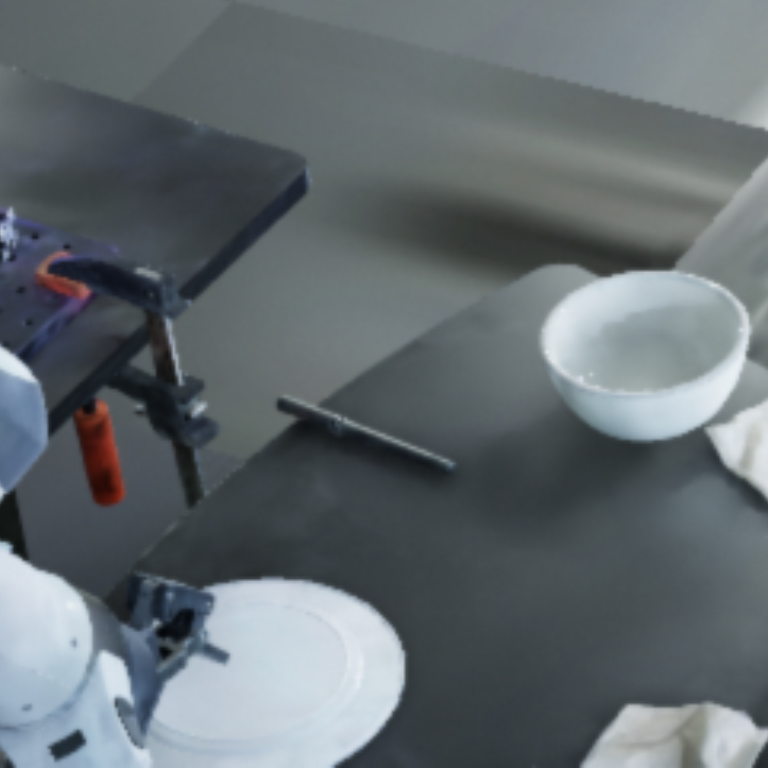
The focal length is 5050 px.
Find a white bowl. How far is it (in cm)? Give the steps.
Position in the image: (638, 387)
Endpoints: (542, 355), (745, 355)
Size in pixels = 745 − 542 = 203 px
Actual size ≈ 12.7 cm
Depth = focal length × actual size / size in pixels = 5050 × 12.7 / 203 = 315.9 cm
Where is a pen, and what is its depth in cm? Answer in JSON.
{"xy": [412, 450], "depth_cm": 316.7}
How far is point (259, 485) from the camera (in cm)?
316.5
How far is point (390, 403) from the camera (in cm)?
322.4
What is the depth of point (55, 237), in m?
3.24
